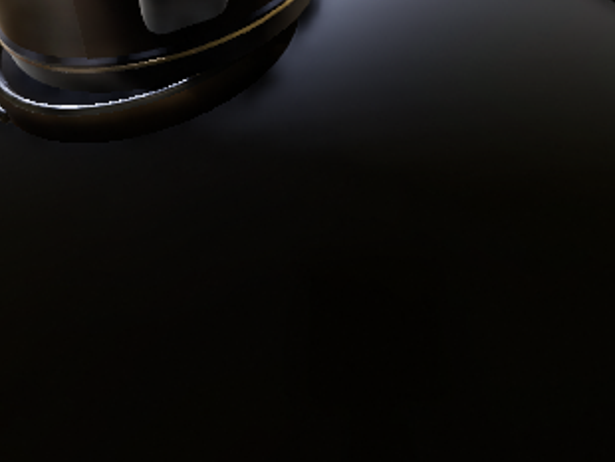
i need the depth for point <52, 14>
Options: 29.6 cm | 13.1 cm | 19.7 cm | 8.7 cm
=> 19.7 cm
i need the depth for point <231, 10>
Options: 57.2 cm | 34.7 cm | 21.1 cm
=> 21.1 cm
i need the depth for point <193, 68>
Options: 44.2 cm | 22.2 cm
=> 22.2 cm
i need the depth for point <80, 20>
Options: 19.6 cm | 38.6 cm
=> 19.6 cm
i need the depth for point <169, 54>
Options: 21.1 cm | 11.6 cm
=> 21.1 cm
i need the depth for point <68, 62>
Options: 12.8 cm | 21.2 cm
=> 21.2 cm
